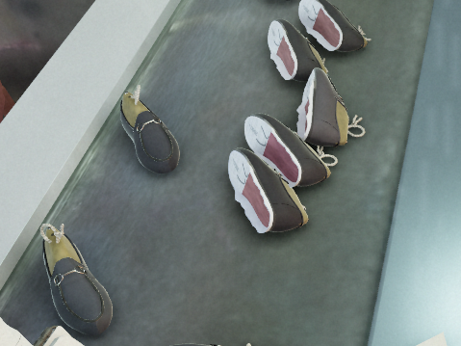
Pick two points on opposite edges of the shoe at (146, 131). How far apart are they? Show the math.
Actual size ≈ 7.1 cm
Endpoints: (133, 141), (162, 122)
Apparent size = √((162 - 133)² + (141 - 122)²) = 35 px
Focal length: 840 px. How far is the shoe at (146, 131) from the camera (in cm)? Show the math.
Depth = focal length × actual size / apparent size = 840 × 7.1 / 35 = 170.4 cm
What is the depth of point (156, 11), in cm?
214.1
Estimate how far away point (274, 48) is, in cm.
195.2
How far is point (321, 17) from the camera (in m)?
1.976
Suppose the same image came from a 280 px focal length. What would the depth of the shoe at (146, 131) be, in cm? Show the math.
Depth = focal length × actual size / apparent size = 280 × 7.1 / 35 = 56.8 cm
